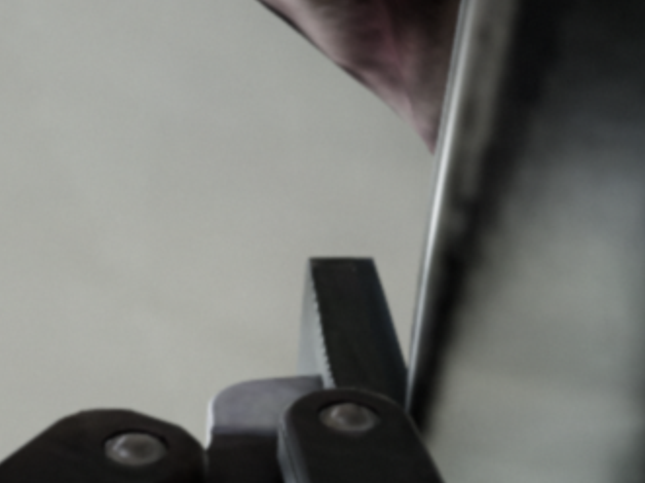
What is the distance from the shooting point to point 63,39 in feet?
0.598

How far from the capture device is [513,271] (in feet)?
0.360

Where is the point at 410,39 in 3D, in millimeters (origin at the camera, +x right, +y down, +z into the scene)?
(6, -13, 98)

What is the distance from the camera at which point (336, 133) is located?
7.55 inches

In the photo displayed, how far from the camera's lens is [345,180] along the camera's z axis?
199 millimetres

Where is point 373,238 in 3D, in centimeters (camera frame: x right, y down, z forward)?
(0.7, 0.0, 20.8)

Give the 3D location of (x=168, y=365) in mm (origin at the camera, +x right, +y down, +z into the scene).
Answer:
(-24, 20, 236)

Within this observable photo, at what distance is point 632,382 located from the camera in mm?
120

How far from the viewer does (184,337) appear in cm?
23.0

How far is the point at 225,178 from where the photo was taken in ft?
0.657

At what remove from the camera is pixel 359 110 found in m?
0.188

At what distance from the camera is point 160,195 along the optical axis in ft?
0.670
